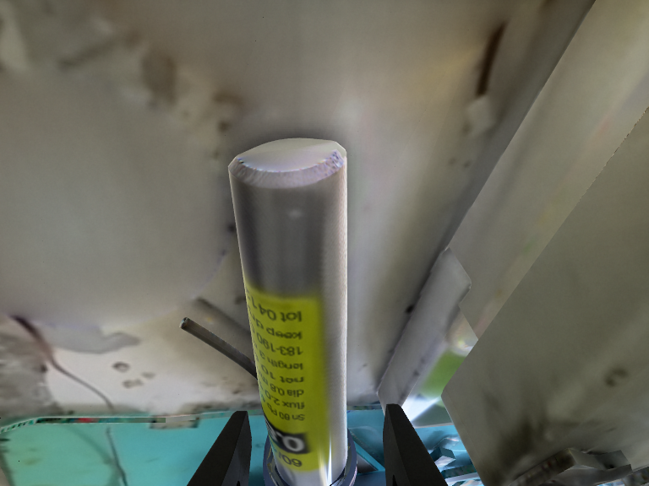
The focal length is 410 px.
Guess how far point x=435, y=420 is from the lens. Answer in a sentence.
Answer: Point x=435, y=420 appears at a camera distance of 12.7 centimeters.
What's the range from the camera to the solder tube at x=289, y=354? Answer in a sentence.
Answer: The camera sees the solder tube at x=289, y=354 at a depth of 7.4 centimeters.
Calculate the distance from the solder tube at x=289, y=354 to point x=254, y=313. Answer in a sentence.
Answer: distance from the solder tube at x=289, y=354 to point x=254, y=313 is roughly 1.0 centimeters
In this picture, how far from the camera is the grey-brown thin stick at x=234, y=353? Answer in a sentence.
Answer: The grey-brown thin stick at x=234, y=353 has a depth from the camera of 9.4 centimeters.
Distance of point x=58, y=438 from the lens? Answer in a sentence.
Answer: Relative to the camera, point x=58, y=438 sits at a depth of 10.9 centimeters.
